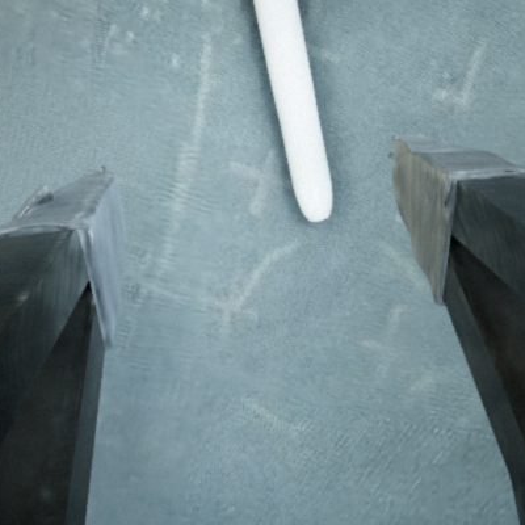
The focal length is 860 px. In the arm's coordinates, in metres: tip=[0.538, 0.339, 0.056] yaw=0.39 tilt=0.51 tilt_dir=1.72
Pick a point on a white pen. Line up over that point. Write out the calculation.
White pen: pixel (285, 32)
Where the gripper would land: (185, 118)
Error right in the image ≈ 0.028 m
Error up in the image ≈ 0.022 m
Image right, in the arm's axes = (cos(yaw), sin(yaw)) = (cos(0.39), sin(0.39)) = (0.925, 0.380)
Image up, in the arm's axes = (-sin(yaw), cos(yaw)) = (-0.380, 0.925)
Move = error right × image right + error up × image up = 0.028 × (0.925, 0.380) + 0.022 × (-0.380, 0.925) = (0.018, 0.031) m
Goal = tip + move = (0.538, 0.339) + (0.018, 0.031) = (0.556, 0.370) m
Length of the move = √(0.018² + 0.031²) = 0.036 m
Lined up before the move (within 0.02 m)? 0.036 ≥ 0.02, so no
